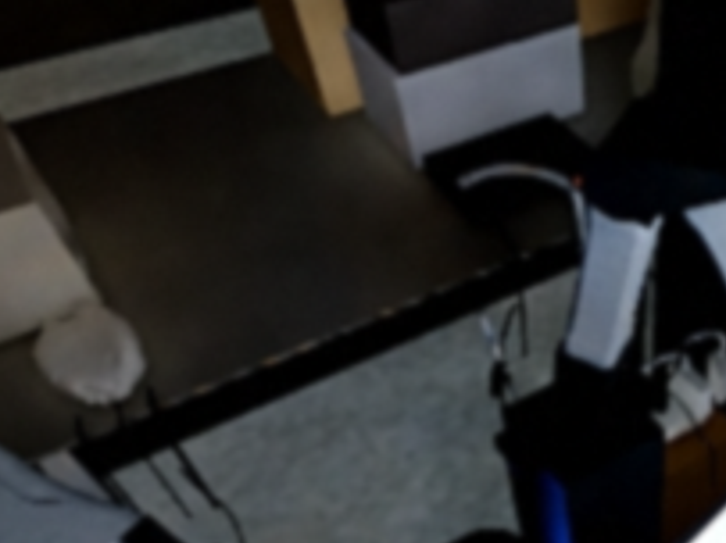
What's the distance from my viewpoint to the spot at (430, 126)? ~1325 mm
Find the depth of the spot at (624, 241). ~671 mm
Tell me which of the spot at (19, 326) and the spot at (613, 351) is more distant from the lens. the spot at (19, 326)
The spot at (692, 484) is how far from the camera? ~1187 mm
